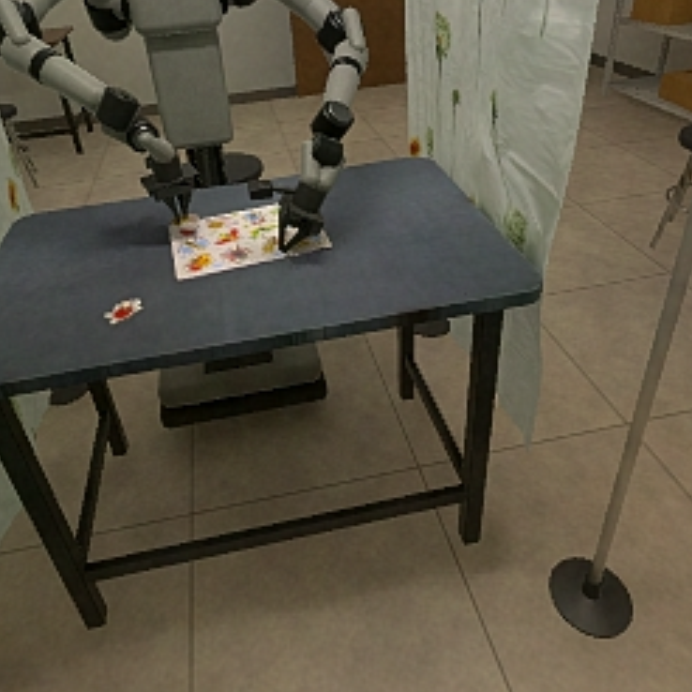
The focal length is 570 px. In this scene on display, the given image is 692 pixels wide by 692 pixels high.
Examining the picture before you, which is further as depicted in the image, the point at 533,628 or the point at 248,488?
the point at 248,488

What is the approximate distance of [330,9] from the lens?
106.3 cm

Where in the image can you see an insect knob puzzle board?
[212,223]

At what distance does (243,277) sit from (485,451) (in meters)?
0.622

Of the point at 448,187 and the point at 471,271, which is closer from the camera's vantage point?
the point at 471,271

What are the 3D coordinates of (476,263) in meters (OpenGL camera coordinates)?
(0.226, 0.160, -1.011)

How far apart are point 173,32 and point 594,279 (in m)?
1.766

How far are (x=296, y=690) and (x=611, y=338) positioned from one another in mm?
1391

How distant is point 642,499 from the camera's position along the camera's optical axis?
5.065ft

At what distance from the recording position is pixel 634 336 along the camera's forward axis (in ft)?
6.506

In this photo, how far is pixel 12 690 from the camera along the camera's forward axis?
4.157ft

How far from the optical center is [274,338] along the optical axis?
2.920 ft

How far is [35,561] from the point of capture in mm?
1464

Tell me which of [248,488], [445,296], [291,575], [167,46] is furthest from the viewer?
[248,488]

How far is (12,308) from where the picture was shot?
3.183 ft

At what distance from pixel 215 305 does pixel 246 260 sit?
0.433 ft

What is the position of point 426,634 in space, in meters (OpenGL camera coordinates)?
(0.155, -0.558, -1.331)

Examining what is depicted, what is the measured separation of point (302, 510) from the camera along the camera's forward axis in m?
1.545
